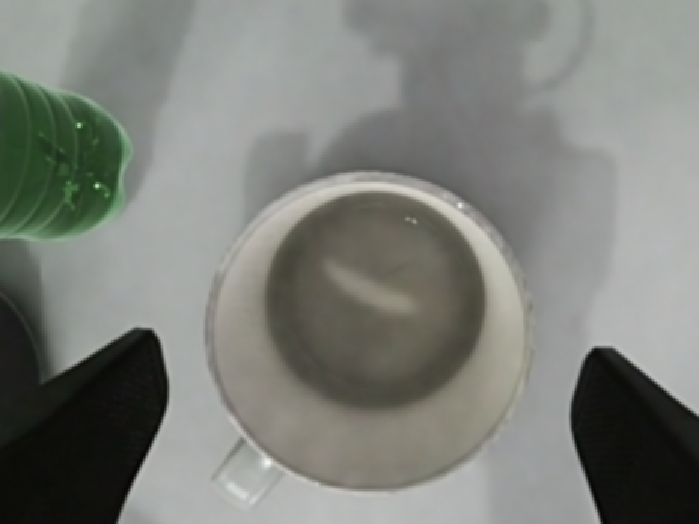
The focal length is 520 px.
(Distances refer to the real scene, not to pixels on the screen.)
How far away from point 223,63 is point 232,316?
0.403ft

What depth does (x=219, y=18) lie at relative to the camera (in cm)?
21.1

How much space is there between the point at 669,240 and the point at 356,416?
15.7cm

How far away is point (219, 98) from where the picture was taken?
0.699 ft

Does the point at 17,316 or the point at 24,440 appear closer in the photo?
the point at 24,440

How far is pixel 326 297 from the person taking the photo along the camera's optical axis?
0.686 ft

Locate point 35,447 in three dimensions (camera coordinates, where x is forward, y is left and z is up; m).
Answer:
(0.068, 0.050, -0.029)

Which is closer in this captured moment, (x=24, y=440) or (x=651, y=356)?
(x=24, y=440)

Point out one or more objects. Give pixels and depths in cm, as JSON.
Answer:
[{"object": "white mug", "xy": [369, 360], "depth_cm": 20.9}]

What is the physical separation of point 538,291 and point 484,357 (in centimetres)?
5.2

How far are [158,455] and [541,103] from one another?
0.772 feet

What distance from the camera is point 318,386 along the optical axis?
0.21m

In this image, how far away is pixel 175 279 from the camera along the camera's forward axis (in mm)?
219

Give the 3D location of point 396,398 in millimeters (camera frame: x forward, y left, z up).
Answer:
(205, -19, -55)

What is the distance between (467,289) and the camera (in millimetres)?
204

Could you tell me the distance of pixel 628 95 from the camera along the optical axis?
20.0 cm

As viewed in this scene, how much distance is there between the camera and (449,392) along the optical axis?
0.18 meters

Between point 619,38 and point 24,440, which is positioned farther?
point 619,38
